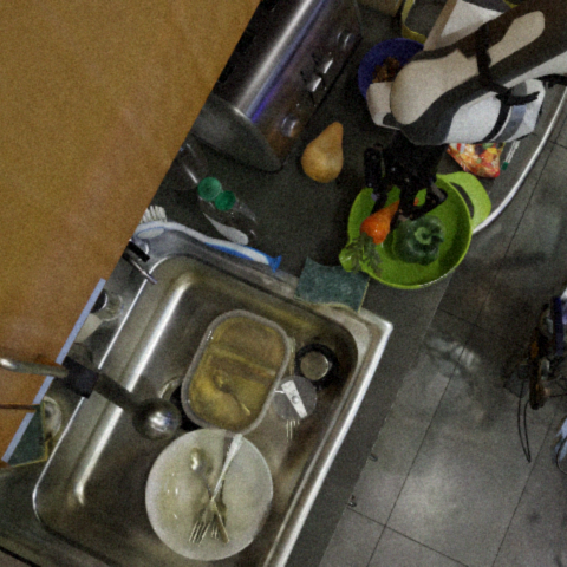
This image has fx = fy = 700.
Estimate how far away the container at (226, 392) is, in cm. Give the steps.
Real span ≈ 20.8 cm
Edge pixels: (210, 429), (260, 316)
Span in the image = √((260 - 210)² + (429 - 316)²) = 124 px
Depth = focal length × real span / span in the image = 700 × 20.8 / 124 = 117.4 cm
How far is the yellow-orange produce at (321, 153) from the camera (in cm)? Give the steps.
Real span ≈ 8.2 cm
Edge pixels: (321, 132), (321, 183)
Span in the image = 183 - 132 = 51 px
Depth = focal length × real span / span in the image = 700 × 8.2 / 51 = 112.5 cm
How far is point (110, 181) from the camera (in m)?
0.592
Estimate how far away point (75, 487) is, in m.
1.200
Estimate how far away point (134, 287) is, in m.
1.146
